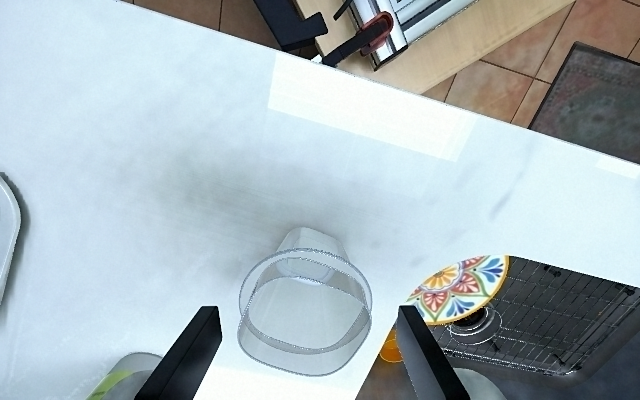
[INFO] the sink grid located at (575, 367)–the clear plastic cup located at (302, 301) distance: 33.7 inches.
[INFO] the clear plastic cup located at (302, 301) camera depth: 6.0 inches.
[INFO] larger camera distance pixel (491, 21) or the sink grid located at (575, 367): The sink grid located at (575, 367).
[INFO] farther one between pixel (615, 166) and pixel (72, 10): Pixel (615, 166).
